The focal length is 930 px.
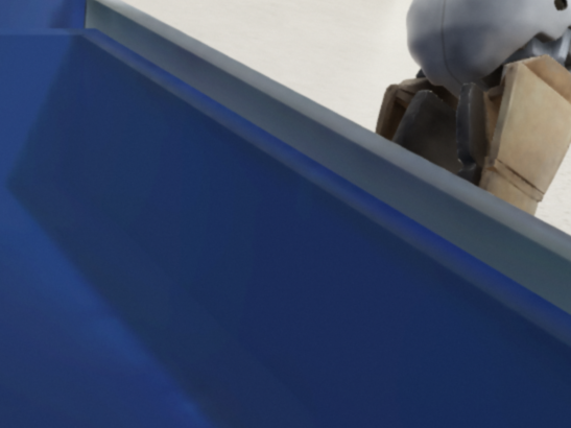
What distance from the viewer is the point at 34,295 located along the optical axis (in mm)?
454

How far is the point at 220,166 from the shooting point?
0.438 metres

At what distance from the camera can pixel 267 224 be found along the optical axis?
1.344 feet

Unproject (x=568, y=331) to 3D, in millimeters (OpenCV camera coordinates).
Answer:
(87, 36, 290)

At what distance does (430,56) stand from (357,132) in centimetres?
7.0

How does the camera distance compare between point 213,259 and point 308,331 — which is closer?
point 308,331

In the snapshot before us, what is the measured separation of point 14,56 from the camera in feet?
1.777

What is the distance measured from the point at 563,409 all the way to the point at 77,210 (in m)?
0.344

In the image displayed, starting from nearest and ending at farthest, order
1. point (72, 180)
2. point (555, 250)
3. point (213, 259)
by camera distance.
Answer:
point (555, 250), point (213, 259), point (72, 180)

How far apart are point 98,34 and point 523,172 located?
28.8 centimetres

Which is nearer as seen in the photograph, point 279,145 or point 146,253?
point 279,145

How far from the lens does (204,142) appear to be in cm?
44.8

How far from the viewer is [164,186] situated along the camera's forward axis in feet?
1.601

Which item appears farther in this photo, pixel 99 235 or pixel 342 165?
pixel 99 235

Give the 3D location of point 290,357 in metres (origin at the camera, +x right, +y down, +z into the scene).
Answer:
(0.002, 0.062, 0.406)

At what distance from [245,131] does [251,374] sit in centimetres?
11.0

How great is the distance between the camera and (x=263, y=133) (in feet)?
1.413

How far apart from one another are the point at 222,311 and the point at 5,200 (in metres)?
0.178

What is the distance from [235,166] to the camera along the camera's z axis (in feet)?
1.400

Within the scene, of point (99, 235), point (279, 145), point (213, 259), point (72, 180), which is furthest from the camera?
point (72, 180)

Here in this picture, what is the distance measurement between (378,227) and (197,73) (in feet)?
0.585

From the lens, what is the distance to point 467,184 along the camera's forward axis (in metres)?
0.355

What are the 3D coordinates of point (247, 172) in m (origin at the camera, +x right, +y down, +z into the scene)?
(-0.017, -0.019, 0.419)
